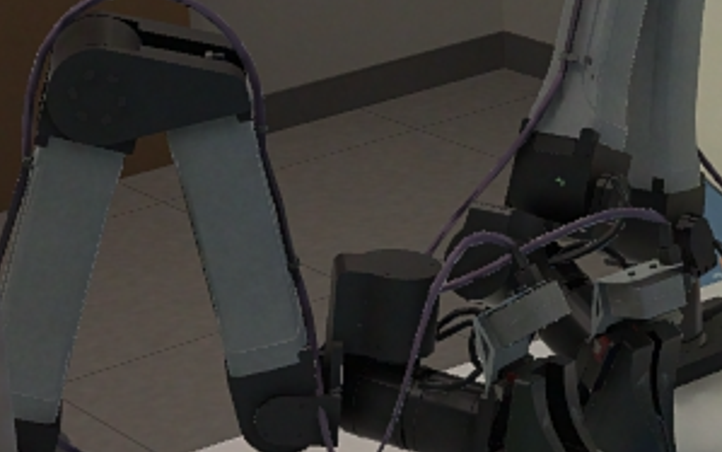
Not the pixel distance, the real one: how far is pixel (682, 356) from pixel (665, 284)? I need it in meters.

0.28

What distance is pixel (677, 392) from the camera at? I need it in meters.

2.04

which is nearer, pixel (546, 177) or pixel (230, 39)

pixel (230, 39)

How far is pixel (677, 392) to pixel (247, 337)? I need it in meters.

0.51

